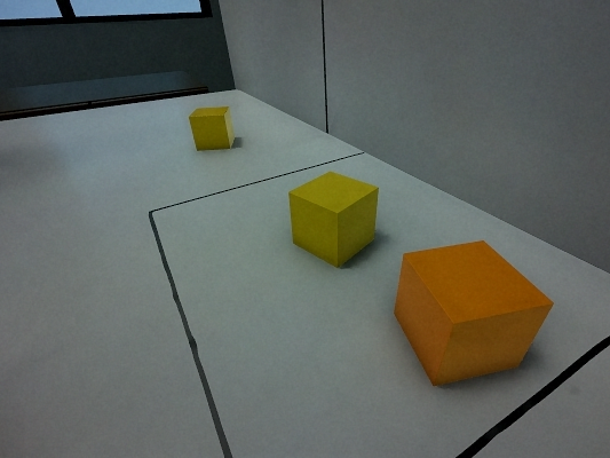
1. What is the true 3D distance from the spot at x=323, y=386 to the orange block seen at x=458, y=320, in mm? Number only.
62
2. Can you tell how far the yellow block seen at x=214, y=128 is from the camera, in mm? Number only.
367
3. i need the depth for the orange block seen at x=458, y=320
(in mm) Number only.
109
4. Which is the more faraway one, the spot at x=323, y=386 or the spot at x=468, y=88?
spot at x=468, y=88
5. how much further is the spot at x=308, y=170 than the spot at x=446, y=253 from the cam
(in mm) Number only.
181
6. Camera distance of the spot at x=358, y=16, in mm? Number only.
292
